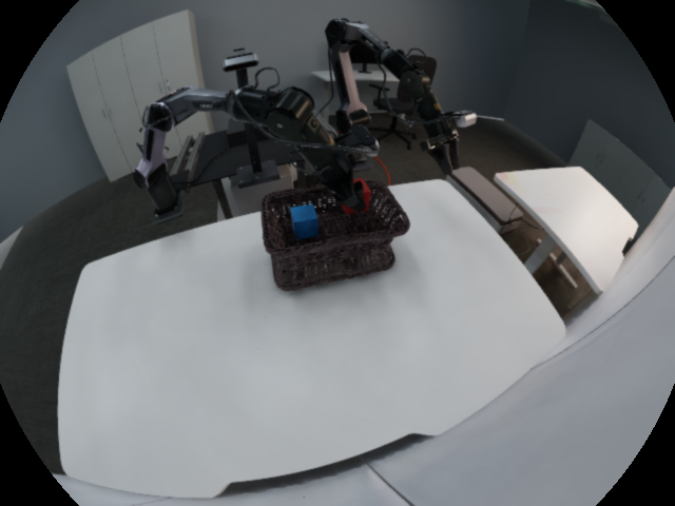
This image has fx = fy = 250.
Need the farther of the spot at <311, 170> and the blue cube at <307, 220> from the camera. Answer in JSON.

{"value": "spot at <311, 170>"}

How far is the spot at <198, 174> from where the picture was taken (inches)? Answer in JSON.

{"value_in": 32}

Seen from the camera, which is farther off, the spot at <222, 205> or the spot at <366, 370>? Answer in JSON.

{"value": "spot at <222, 205>"}

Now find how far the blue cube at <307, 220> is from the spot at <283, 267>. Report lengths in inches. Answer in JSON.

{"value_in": 5}

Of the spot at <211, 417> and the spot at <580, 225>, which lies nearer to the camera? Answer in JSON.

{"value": "spot at <211, 417>"}

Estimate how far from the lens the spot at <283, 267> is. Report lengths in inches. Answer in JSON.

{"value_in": 21}

